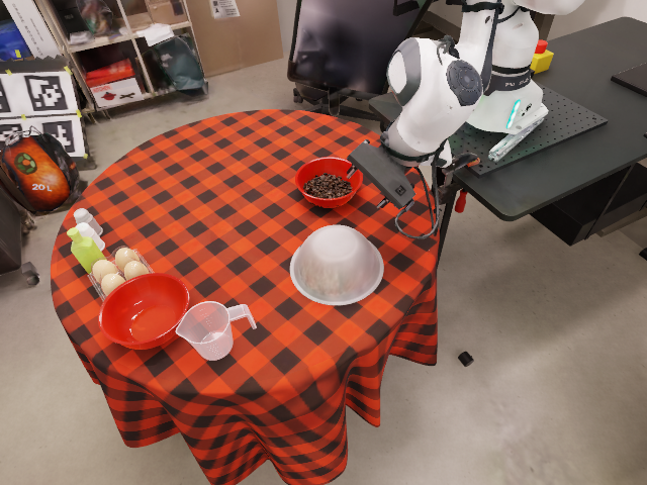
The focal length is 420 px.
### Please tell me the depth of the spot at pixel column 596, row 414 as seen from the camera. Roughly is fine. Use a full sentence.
The distance from the camera to the spot at pixel column 596, row 414 comes out to 1.4 metres.

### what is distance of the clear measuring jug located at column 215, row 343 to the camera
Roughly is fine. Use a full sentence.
The clear measuring jug located at column 215, row 343 has a depth from the camera of 0.7 metres.

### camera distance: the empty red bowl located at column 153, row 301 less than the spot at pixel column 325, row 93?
yes

